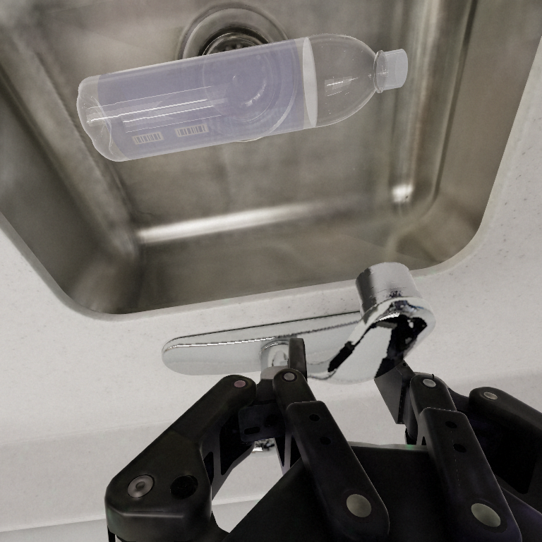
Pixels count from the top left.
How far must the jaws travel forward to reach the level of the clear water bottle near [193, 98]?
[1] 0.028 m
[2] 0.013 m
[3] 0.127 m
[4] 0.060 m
[3] 0.127 m
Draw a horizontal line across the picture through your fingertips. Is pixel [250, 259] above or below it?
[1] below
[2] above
[2] above
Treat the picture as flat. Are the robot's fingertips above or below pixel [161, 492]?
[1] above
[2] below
[1] above
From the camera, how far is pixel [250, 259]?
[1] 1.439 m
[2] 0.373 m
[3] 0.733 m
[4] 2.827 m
[2] 0.373 m
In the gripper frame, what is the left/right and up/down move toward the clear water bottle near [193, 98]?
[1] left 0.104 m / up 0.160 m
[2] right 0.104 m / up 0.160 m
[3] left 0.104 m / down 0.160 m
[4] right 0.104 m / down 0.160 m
[1] left 0.104 m / up 0.160 m
